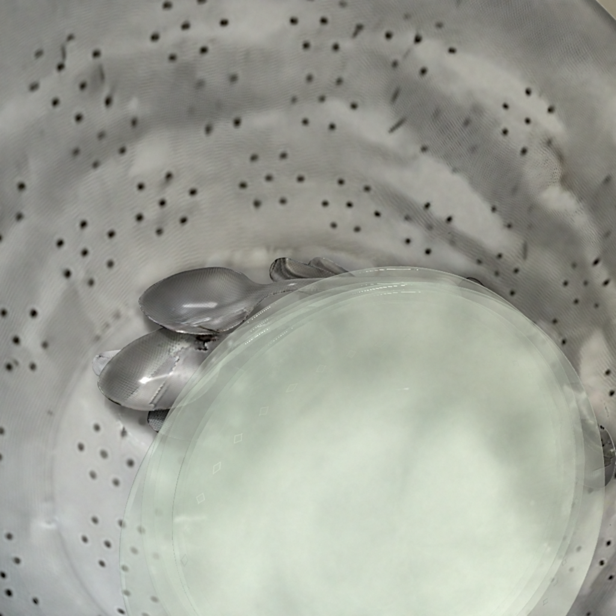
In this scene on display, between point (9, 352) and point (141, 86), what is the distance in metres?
0.14

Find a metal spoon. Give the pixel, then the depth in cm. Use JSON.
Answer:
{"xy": [222, 307], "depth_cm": 15.6}

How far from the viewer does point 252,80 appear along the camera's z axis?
0.374 ft

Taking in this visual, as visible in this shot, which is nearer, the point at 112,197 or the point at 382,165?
the point at 112,197

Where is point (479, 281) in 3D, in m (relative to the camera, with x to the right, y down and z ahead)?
(0.102, -0.016, 0.163)

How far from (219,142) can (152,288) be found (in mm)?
84

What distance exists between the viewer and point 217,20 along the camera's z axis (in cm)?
8.8

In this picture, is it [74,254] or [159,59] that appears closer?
[159,59]

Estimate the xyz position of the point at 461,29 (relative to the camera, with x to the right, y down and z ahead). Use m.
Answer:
(0.072, -0.131, 0.089)

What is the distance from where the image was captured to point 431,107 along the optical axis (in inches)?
4.83

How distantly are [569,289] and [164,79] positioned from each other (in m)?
0.24

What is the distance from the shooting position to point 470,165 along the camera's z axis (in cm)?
13.5

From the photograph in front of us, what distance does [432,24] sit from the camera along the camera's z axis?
0.301 ft

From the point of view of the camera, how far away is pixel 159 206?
0.455 ft

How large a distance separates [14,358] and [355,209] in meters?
0.20

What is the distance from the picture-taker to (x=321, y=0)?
89mm

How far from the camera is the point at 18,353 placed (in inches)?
4.04
